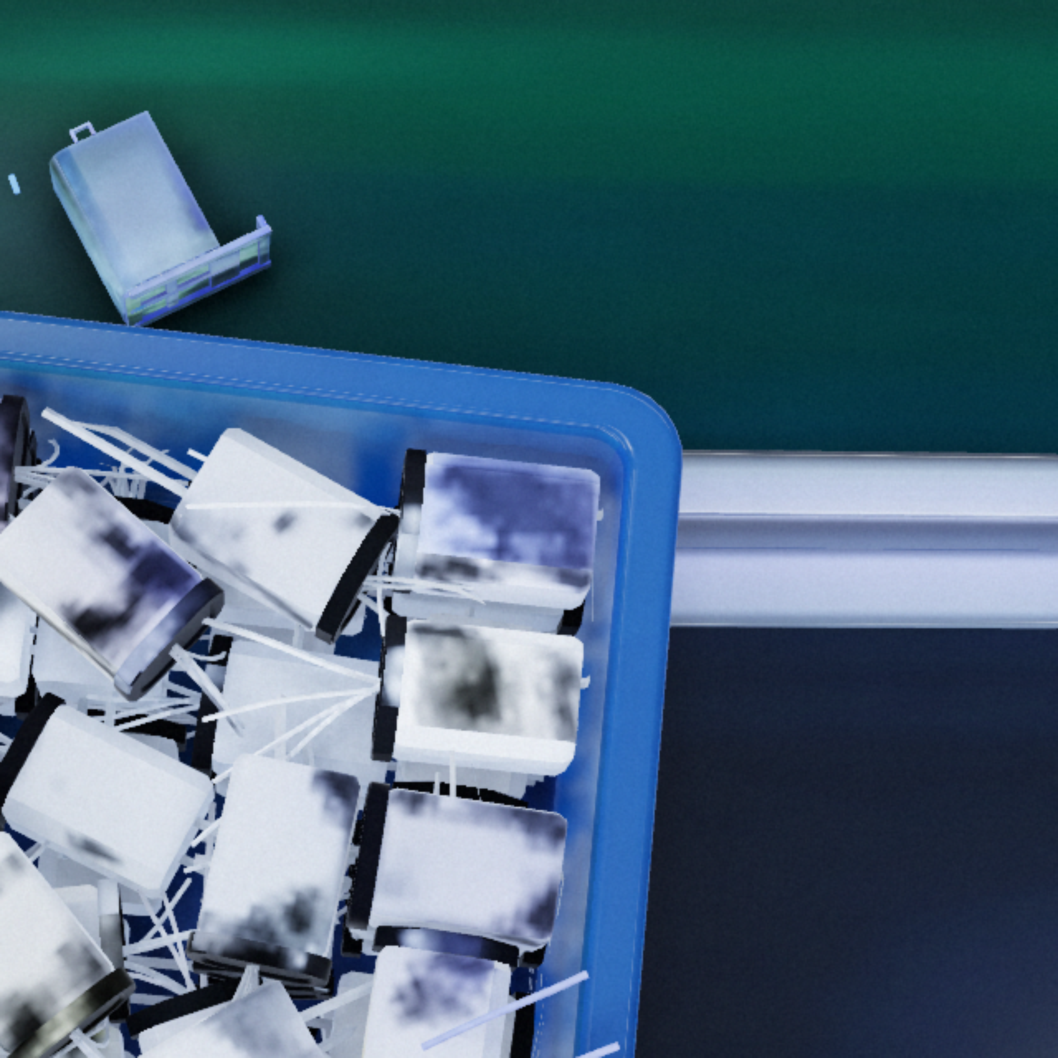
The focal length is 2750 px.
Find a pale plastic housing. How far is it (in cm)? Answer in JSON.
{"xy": [119, 199], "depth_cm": 64.1}
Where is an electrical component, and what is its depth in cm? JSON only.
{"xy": [548, 513], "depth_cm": 57.9}
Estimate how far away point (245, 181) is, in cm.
67.4
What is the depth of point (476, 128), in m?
0.684
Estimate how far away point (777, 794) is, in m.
0.645
